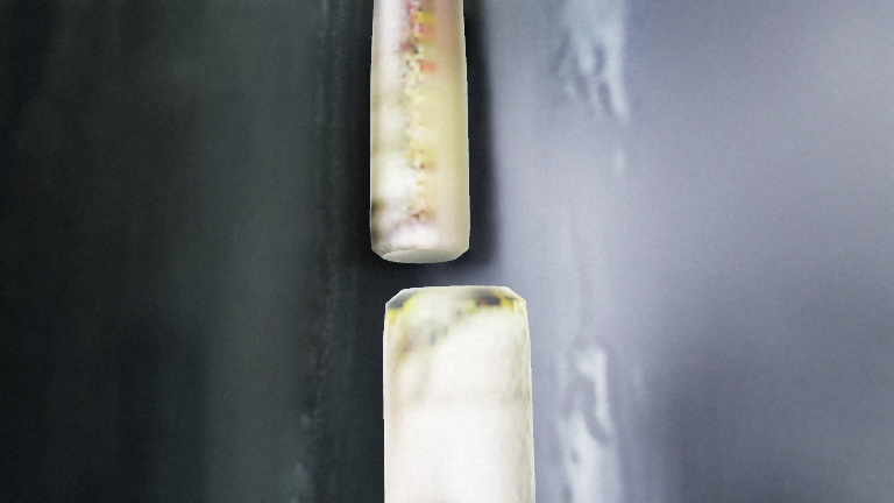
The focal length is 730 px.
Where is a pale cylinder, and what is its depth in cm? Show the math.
Pixel: (441, 375)
Edge pixels: (384, 395), (531, 394)
Apparent size = √((531 − 384)² + (395 − 394)²) = 147 px
Real size ≈ 2.1 cm
Depth = focal length × real size / apparent size = 730 × 2.1 / 147 = 10.4 cm
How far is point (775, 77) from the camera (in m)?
0.16
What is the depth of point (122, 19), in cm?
17.4
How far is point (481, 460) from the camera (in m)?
0.10
